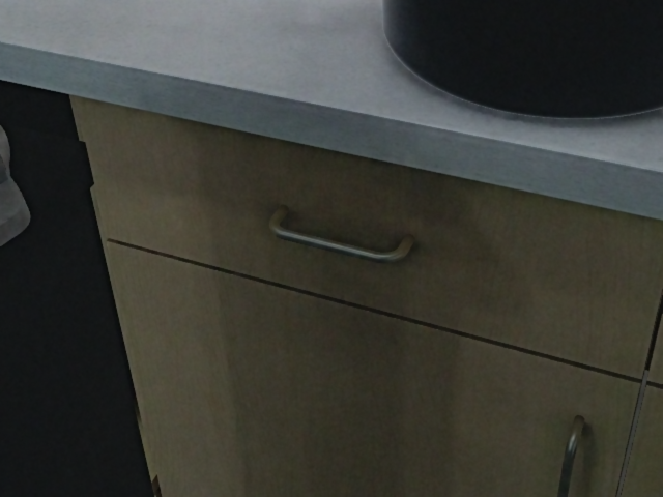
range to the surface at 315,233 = 29.8 inches
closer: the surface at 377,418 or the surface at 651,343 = The surface at 651,343
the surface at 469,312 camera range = 29.2 inches
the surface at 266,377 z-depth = 34.8 inches
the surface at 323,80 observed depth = 26.4 inches
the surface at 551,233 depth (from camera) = 26.4 inches
